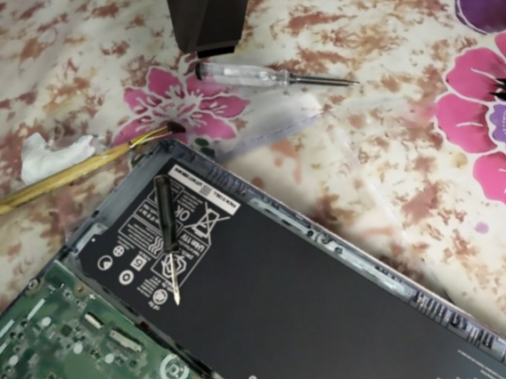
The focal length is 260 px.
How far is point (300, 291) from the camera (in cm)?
15.1
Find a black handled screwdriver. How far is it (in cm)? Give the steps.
Location: (163, 197)
Endpoints: (161, 175), (177, 305)
Size in the image = √((177 - 161)² + (305 - 175)²) = 131 px
Real size ≈ 7.8 cm
Depth = focal length · real size / size in the image = 260 · 7.8 / 131 = 15.5 cm
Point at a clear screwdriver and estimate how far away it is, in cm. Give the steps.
Location: (272, 76)
Endpoints: (199, 72), (359, 83)
Size in the image = √((359 - 199)² + (83 - 72)²) = 160 px
Real size ≈ 13.1 cm
Depth = focal length · real size / size in the image = 260 · 13.1 / 160 = 21.3 cm
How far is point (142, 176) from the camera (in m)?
0.185
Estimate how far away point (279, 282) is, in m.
0.153
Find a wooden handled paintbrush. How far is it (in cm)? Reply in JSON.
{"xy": [171, 126], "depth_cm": 21.3}
